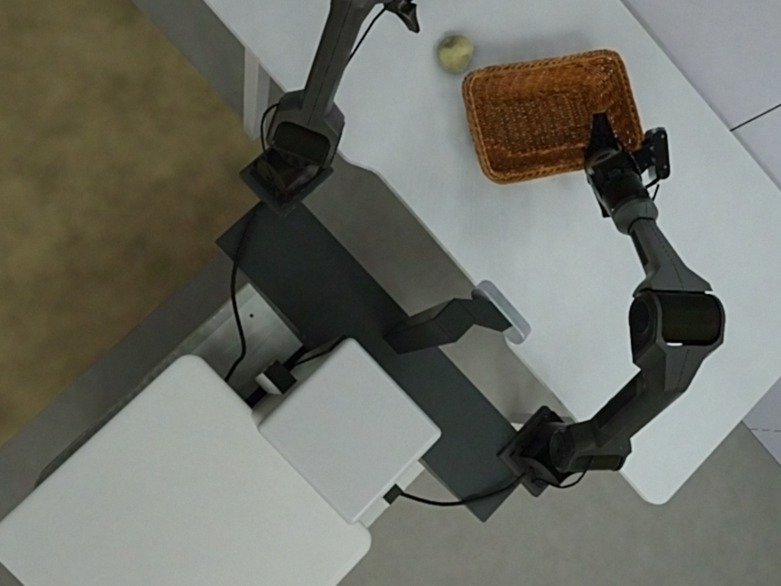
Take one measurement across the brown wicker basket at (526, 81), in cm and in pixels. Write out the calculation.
Physical size: about 19.2 cm
Edge pixels: (542, 58), (564, 172)
Size in pixels = sqrt((564 - 542)^2 + (172 - 58)^2) = 116 px
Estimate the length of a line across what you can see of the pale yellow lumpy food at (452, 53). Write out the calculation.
Physical size: about 6.0 cm
Edge pixels: (445, 68), (462, 35)
Size in pixels = sqrt((462 - 445)^2 + (68 - 35)^2) = 37 px
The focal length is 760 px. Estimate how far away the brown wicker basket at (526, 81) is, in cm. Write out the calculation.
Depth = focal length * physical size / size in pixels = 760 * 19.2 / 116 = 125.8 cm
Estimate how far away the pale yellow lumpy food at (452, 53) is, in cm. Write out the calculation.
Depth = focal length * physical size / size in pixels = 760 * 6.0 / 37 = 123.2 cm
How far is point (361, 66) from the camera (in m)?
1.288
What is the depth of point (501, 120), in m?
1.307
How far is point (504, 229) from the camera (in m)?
1.309
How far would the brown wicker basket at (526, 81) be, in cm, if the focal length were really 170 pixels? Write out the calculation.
Depth = focal length * physical size / size in pixels = 170 * 19.2 / 116 = 28.1 cm
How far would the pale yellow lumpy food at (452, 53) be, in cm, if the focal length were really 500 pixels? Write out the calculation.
Depth = focal length * physical size / size in pixels = 500 * 6.0 / 37 = 81.1 cm
